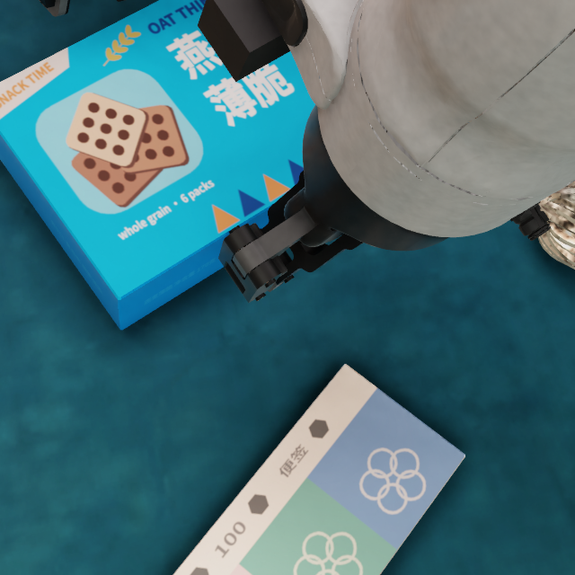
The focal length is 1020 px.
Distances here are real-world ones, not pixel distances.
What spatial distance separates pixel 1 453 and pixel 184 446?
0.091m

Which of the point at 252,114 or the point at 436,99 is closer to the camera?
the point at 436,99

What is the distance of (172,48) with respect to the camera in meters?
0.558

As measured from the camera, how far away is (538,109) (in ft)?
0.802

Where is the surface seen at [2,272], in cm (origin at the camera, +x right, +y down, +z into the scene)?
(-15.3, -0.8, 54.4)

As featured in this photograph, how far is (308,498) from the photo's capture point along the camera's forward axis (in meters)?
0.502

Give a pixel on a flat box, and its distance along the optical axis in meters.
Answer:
(343, 461), 0.512 meters

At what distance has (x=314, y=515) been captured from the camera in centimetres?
49.9

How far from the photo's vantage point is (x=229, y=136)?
0.541m

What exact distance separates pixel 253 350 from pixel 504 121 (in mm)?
307

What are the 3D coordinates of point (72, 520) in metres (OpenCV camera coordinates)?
(-0.106, 0.114, 0.499)

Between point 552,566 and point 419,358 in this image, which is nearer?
point 552,566

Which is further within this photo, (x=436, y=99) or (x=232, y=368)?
(x=232, y=368)

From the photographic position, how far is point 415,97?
282 millimetres

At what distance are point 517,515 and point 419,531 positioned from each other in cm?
5.4

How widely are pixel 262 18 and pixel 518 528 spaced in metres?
0.307

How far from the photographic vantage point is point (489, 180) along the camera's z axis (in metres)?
0.292

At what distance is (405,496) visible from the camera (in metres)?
0.509
